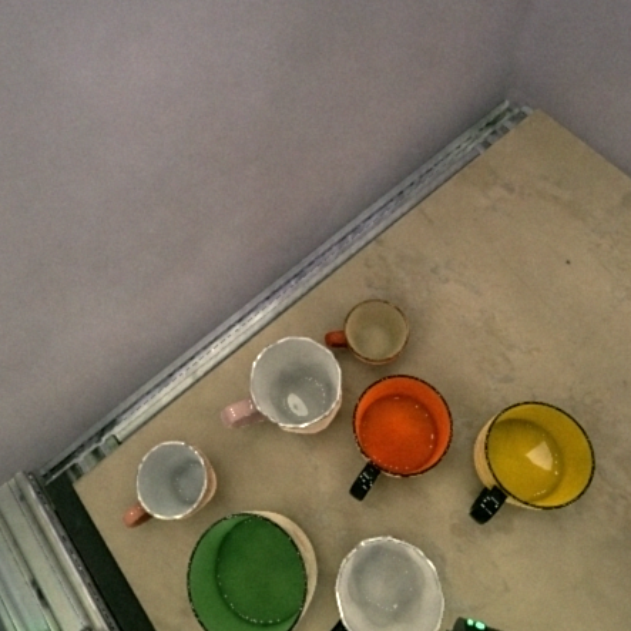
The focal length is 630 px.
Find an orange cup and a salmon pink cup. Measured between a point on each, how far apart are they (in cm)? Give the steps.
Orange cup: at (415, 418), depth ≈ 64.2 cm
Salmon pink cup: at (188, 472), depth ≈ 66.1 cm
Difference across the image ≈ 24.2 cm
Depth difference = 66.1 - 64.2 = 1.9 cm
Total distance = sqrt(difference across the image^2 + depth difference^2) = sqrt(24.2^2 + 1.9^2) = 24.3 cm
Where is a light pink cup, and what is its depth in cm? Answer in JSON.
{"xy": [281, 393], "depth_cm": 67.2}
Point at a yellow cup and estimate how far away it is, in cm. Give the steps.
Location: (534, 449)
Opposite edges: (475, 469), (590, 444)
Apparent size = sqrt((590 - 475)^2 + (469 - 444)^2) = 118 px
Actual size ≈ 10.4 cm
Depth = focal length * actual size / apparent size = 630 * 10.4 / 118 = 55.5 cm
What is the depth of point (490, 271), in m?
0.695
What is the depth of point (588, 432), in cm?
61.7
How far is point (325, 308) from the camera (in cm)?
71.1
